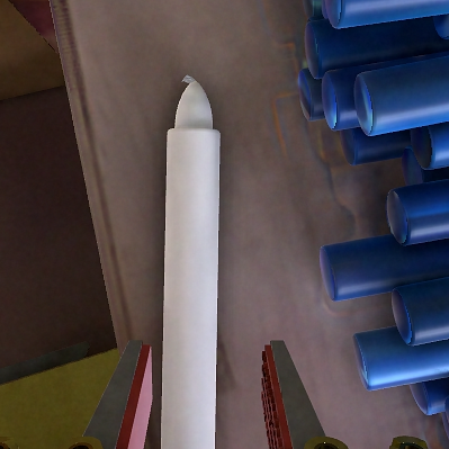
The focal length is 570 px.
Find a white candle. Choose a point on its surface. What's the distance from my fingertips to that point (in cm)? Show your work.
Where the fingertips would meet: at (206, 373), depth ≈ 19.6 cm
White candle: at (195, 256), depth ≈ 23.8 cm
Forward = object depth − fingertip depth = 23.8 − 19.6 = 4.2 cm
Right of the fingertips ≈ -0.5 cm
Down from the fingertips ≈ -3.6 cm
Straight-line distance = √(forward² + right² + down²) = √(4.2² + (-0.5)² + (-3.6)²) = 5.6 cm
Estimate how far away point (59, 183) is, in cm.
100.1
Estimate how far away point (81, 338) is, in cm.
99.1
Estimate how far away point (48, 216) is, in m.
1.00
